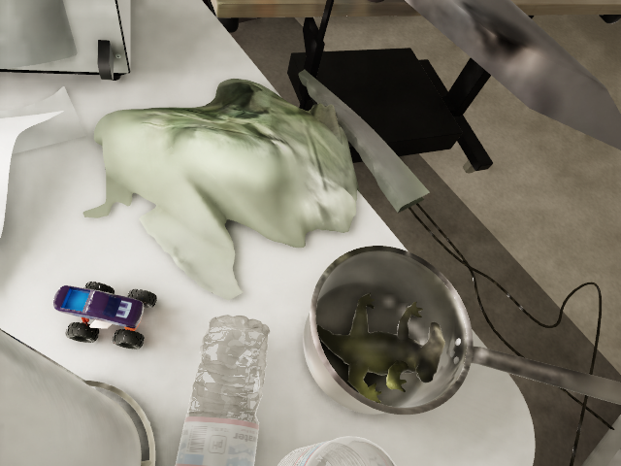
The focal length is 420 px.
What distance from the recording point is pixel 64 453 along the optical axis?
0.158 metres

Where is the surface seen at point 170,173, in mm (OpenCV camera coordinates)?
(-152, -65, 454)

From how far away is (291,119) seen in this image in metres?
0.544

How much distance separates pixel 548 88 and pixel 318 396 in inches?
25.01

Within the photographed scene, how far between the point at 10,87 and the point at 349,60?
120.9 cm

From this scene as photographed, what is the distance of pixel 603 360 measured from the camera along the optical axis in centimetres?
138.0

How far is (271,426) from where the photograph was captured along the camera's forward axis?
38.9cm

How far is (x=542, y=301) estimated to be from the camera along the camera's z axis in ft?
4.742

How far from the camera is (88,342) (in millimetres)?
384

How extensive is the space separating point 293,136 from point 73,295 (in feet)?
0.978

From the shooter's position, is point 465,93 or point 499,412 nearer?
point 499,412

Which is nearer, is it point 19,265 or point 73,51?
point 19,265

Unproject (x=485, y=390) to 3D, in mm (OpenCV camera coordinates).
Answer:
(189, 170, 451)

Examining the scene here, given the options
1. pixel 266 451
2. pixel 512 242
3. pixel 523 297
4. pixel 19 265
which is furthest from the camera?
pixel 512 242

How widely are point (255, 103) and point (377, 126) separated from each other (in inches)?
35.36

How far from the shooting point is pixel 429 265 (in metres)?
0.412

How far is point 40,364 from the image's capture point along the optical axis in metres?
0.168
